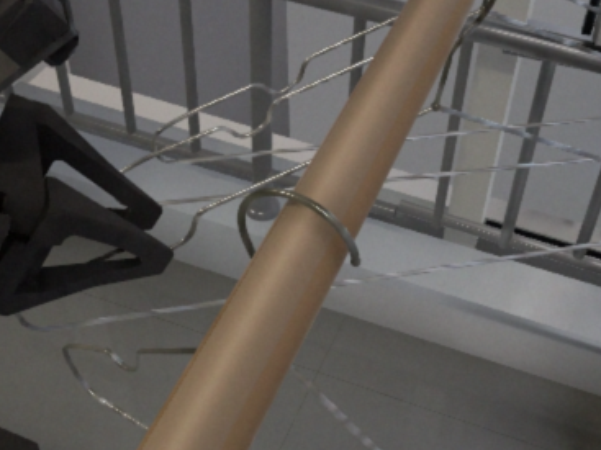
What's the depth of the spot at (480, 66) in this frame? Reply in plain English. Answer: That's 1.40 m.
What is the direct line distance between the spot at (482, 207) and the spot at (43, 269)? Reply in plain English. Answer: It comes to 1.24 m.
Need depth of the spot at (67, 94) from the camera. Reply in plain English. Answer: Maybe 1.71 m.
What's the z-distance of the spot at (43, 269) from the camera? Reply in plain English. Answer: Roughly 0.42 m from the viewpoint.
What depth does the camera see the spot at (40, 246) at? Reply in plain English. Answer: Its depth is about 0.38 m.
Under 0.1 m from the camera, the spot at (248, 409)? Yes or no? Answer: No
